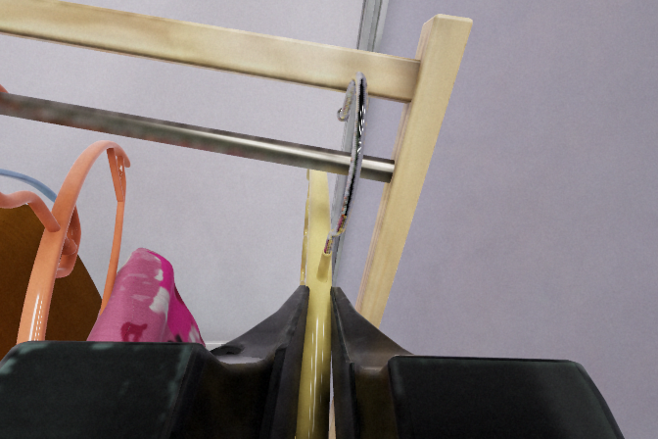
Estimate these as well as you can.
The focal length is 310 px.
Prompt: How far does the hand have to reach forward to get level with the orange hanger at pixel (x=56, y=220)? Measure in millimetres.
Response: Approx. 56 mm.

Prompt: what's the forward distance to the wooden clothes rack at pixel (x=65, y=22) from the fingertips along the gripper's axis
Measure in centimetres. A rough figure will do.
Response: Approx. 6 cm.

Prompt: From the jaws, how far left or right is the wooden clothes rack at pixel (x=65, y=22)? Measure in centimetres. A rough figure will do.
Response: Left by 9 cm.

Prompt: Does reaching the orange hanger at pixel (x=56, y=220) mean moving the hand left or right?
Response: Left.

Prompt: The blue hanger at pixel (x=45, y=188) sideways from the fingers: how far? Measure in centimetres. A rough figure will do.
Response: Left by 34 cm.

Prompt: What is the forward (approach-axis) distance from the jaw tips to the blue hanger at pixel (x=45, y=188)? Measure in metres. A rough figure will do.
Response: Approx. 0.22 m.

